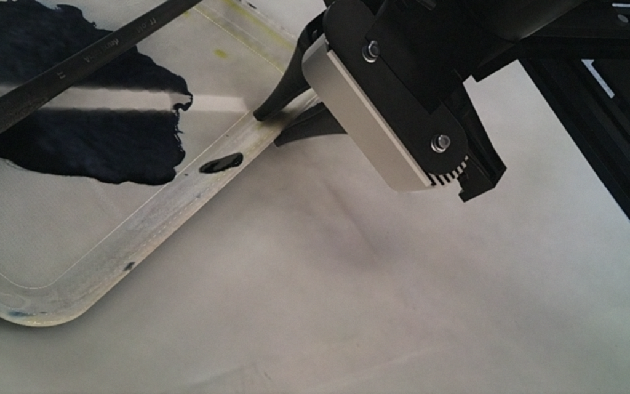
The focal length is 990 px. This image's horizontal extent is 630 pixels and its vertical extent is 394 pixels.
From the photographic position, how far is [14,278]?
399 millimetres

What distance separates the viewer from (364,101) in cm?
37.5

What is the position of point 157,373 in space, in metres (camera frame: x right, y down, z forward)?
(-0.064, 0.072, 0.403)

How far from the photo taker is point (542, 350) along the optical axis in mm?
496

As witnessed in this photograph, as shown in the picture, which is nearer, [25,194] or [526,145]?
[25,194]

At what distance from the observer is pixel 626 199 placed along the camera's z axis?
0.695 m

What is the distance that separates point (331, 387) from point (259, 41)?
0.219 m

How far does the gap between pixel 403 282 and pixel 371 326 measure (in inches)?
1.46

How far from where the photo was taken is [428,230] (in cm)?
52.5

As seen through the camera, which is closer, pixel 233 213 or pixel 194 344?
pixel 194 344

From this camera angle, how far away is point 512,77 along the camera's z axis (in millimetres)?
660

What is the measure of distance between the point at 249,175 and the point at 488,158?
4.73 inches

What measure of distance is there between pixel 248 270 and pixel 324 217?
6.1 cm

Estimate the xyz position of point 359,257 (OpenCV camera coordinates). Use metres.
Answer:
(0.022, 0.030, 0.492)

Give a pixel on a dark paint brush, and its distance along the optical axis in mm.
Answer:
(12,101), 434 mm

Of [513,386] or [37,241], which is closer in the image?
[37,241]

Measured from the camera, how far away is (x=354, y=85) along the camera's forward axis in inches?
14.68

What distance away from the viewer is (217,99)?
1.699ft
